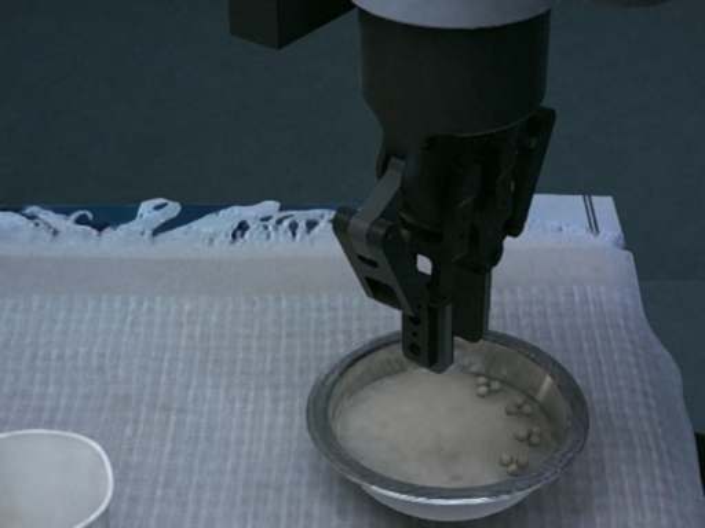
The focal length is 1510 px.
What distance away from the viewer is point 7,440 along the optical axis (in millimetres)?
649

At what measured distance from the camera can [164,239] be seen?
93.6cm

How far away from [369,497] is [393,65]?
0.25m

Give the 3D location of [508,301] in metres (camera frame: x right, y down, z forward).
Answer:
(0.091, 0.022, 0.874)

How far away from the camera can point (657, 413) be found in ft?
2.58

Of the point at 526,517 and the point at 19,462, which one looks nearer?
the point at 19,462

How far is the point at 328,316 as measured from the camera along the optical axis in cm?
86.4

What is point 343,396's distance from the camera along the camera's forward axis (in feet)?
2.48

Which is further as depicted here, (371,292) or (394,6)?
(371,292)

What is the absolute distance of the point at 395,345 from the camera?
30.55 inches

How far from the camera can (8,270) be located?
0.91 m

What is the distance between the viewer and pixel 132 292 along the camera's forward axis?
2.913 ft

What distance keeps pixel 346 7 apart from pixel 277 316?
0.28 metres

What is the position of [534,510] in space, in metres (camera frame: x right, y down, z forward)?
(0.088, 0.119, 0.727)

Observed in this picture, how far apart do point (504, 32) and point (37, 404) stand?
14.47 inches

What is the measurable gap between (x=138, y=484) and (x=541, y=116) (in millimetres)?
272

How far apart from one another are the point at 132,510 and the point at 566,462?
0.21 metres

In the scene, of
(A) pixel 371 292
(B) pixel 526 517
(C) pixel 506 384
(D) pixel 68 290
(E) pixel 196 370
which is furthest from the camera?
(D) pixel 68 290

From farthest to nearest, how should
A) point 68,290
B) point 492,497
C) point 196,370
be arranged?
point 68,290
point 196,370
point 492,497

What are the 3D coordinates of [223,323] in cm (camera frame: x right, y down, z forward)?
(-7.3, 3.4, 86.0)

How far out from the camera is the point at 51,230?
94.7 cm

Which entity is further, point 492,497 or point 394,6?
point 492,497

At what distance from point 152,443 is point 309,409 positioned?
0.310 feet
